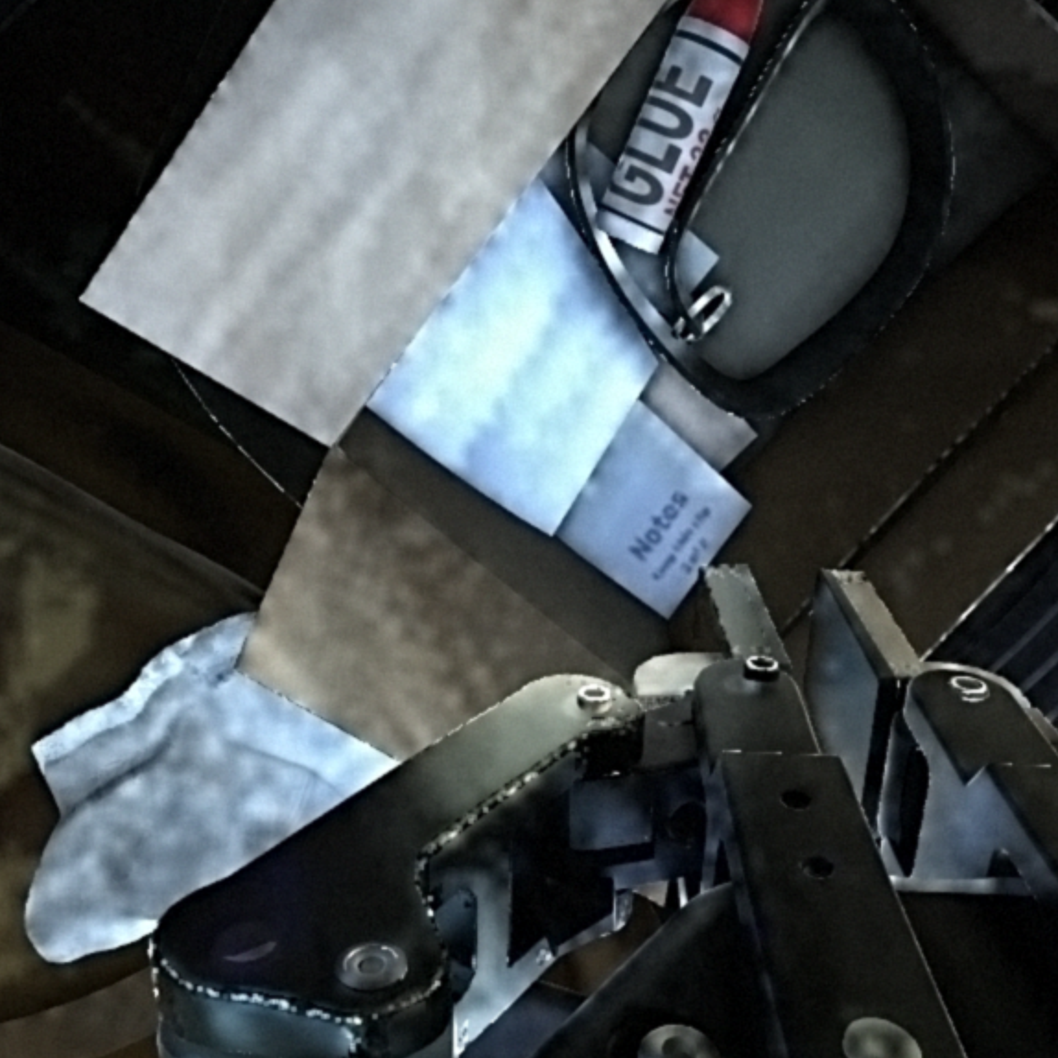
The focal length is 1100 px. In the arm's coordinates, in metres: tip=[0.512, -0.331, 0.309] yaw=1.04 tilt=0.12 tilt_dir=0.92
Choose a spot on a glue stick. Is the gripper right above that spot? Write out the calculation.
Glue stick: pixel (671, 98)
Spot straight below the gripper: (537, 280)
Offset right in the image ≈ 0.060 m
Offset up in the image ≈ 0.084 m
Image right, in the arm's axes = (cos(yaw), sin(yaw)) = (cos(1.04), sin(1.04)) = (0.506, 0.862)
Image up, in the arm's axes = (-sin(yaw), cos(yaw)) = (-0.862, 0.506)
Move = offset right · image right + offset up · image up = 0.060 · (0.506, 0.862) + 0.084 · (-0.862, 0.506) = (-0.042, 0.094) m
Target = tip + move = (0.512, -0.331) + (-0.042, 0.094) = (0.470, -0.237) m
Length of the move = √((-0.042)² + 0.094²) = 0.103 m
Lined up (within 0.02 m)? 0.103 ≥ 0.02, so no
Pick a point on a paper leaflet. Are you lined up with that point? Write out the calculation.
Paper leaflet: pixel (673, 493)
Spot straight below the gripper: (537, 280)
Offset right in the image ≈ 0.073 m
Offset up in the image ≈ -0.108 m
Image right, in the arm's axes = (cos(yaw), sin(yaw)) = (cos(1.04), sin(1.04)) = (0.506, 0.862)
Image up, in the arm's axes = (-sin(yaw), cos(yaw)) = (-0.862, 0.506)
Move = offset right · image right + offset up · image up = 0.073 · (0.506, 0.862) + (-0.108) · (-0.862, 0.506) = (0.130, 0.008) m
Target = tip + move = (0.512, -0.331) + (0.130, 0.008) = (0.642, -0.323) m
Length of the move = √(0.130² + 0.008²) = 0.130 m
Lined up (within 0.02 m)? 0.130 ≥ 0.02, so no
